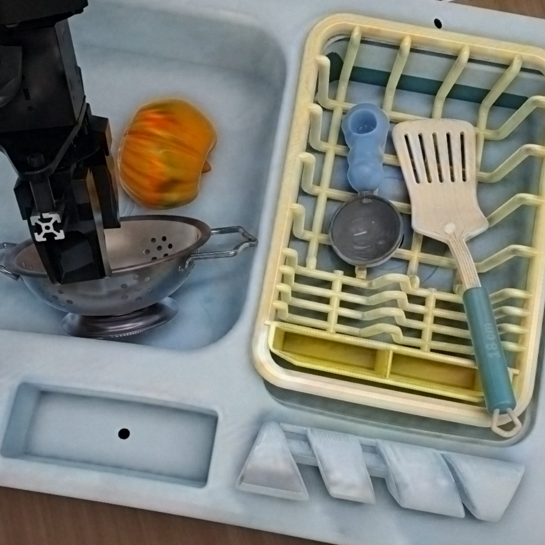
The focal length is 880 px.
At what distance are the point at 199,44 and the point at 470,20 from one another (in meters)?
0.141

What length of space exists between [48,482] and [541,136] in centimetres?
30.4

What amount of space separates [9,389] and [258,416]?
114mm

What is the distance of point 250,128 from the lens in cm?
48.4

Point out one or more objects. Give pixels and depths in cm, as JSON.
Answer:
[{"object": "slotted spatula", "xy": [455, 213], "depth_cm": 45.2}, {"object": "grey scoop", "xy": [362, 228], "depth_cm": 45.9}, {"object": "metal colander", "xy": [150, 280], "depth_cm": 39.7}, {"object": "orange pumpkin like toy", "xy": [157, 133], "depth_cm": 45.5}, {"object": "yellow dish drainer", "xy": [309, 354], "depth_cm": 43.6}]

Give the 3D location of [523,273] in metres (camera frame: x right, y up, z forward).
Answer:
(0.130, 0.000, 0.452)

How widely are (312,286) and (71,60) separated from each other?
170 mm

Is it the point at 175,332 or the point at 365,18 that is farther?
the point at 175,332

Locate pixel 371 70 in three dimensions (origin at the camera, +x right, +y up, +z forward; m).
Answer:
(0.053, 0.108, 0.469)

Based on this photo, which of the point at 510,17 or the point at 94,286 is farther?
the point at 510,17

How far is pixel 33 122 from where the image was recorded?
0.328 meters

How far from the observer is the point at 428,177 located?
468mm

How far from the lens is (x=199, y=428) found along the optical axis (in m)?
0.434

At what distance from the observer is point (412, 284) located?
1.459 feet

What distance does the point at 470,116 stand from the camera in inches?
18.97

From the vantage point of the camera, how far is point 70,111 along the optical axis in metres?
0.327

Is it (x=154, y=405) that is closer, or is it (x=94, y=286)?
(x=94, y=286)

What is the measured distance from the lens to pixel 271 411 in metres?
0.398
